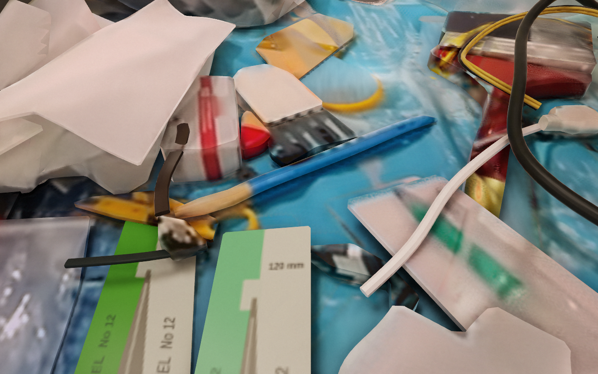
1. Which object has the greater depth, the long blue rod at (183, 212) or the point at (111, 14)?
the point at (111, 14)
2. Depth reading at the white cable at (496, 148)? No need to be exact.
20 cm
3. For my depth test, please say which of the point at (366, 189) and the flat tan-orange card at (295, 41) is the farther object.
the flat tan-orange card at (295, 41)
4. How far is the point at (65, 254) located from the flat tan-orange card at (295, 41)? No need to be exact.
24 cm
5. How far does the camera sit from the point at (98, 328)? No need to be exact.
16 cm
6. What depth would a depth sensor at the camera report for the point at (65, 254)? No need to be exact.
19 cm
